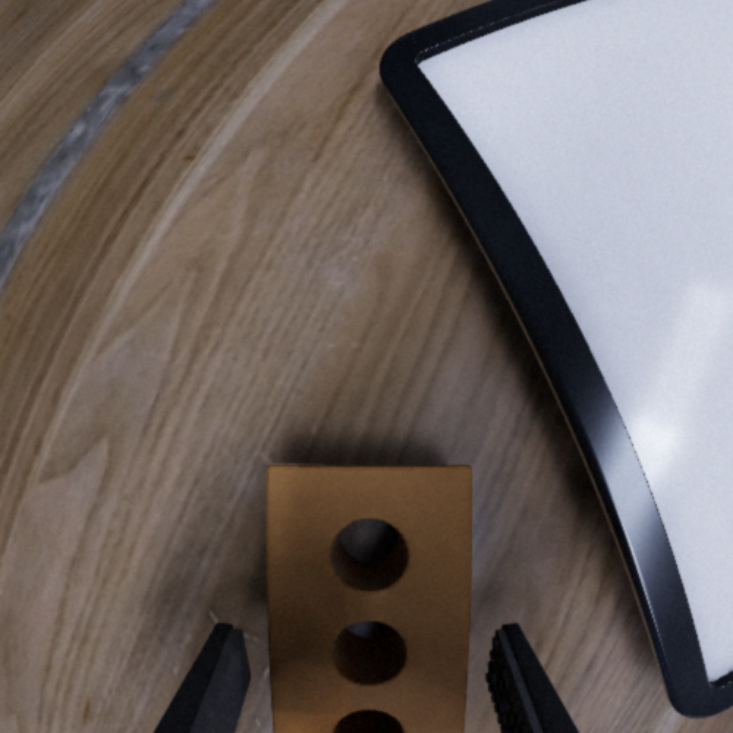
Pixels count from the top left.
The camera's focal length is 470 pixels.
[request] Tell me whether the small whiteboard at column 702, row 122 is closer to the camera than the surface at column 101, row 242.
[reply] Yes
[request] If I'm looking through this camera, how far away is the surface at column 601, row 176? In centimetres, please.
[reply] 13.2 cm
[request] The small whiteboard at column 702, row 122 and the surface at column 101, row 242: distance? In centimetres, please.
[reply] 24.0 cm
